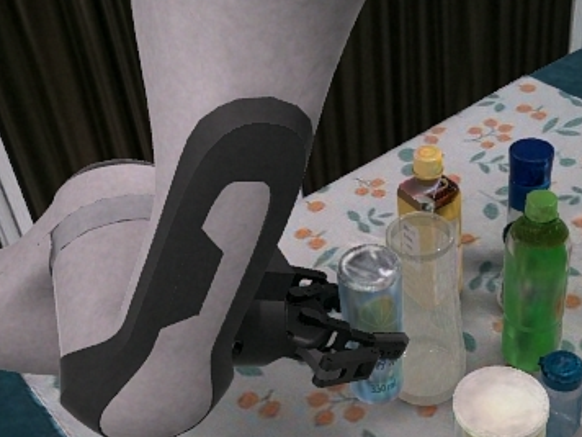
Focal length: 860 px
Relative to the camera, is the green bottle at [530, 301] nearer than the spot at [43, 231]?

nope

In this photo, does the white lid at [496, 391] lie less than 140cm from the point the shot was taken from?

yep

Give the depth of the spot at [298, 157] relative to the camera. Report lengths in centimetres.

39.1cm

